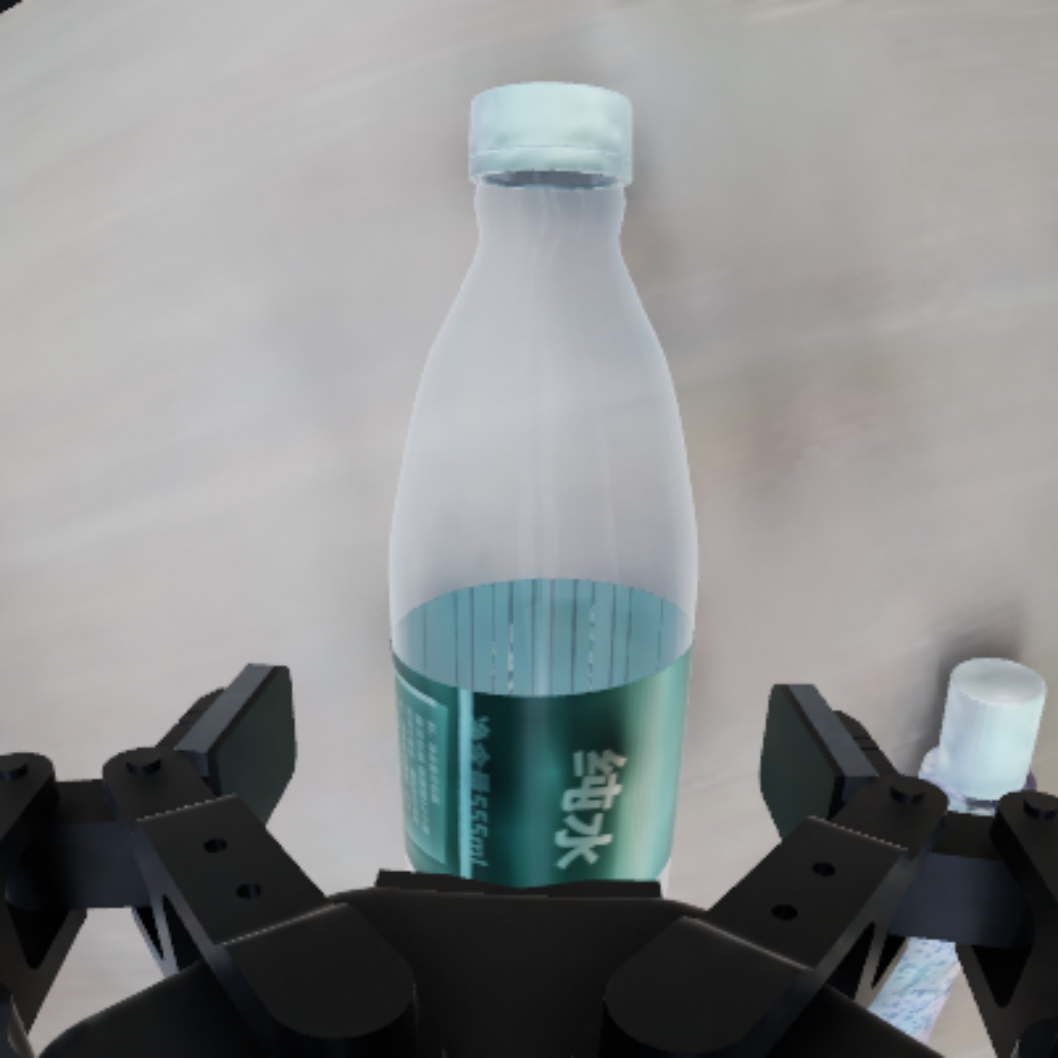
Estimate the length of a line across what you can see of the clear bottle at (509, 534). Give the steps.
Actual size ≈ 5.9 cm
Opposite edges: (390, 534), (697, 534)
Size in the image = 697 - 390 = 307 px
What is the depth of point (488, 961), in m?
0.074
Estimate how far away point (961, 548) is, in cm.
21.0
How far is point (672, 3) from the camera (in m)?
0.170
